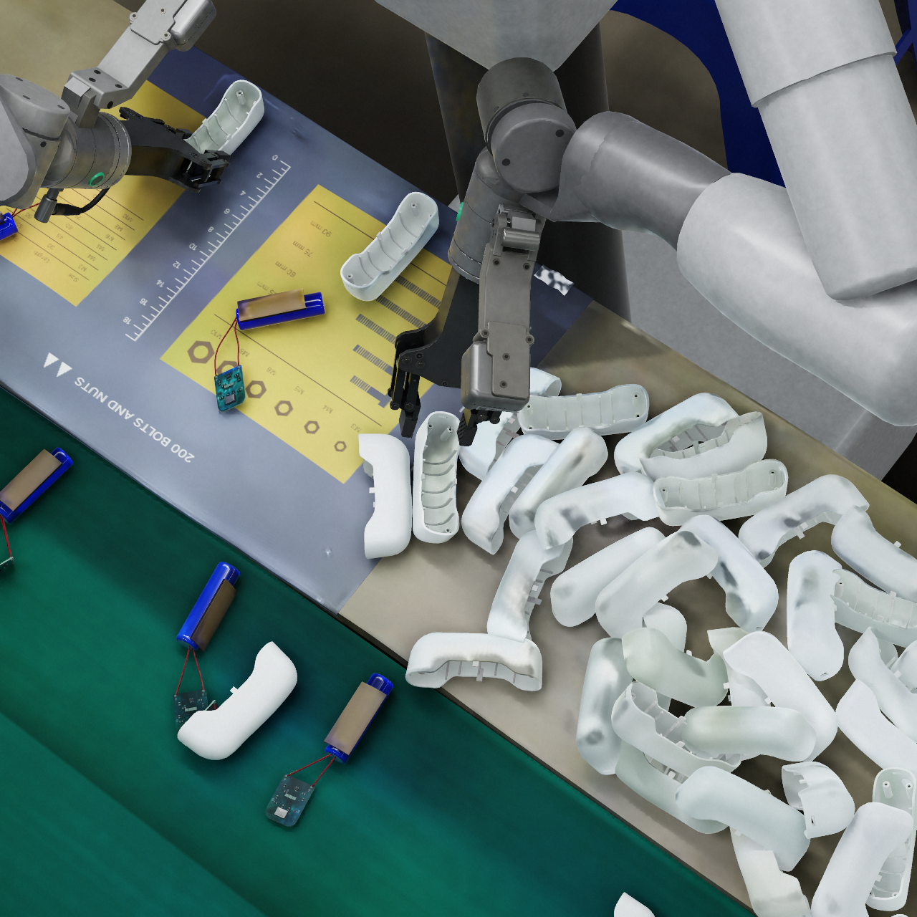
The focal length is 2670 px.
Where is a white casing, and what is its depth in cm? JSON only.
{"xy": [430, 494], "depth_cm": 197.7}
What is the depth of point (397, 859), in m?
1.871
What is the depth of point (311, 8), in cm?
310.0
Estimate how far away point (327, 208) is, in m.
2.098
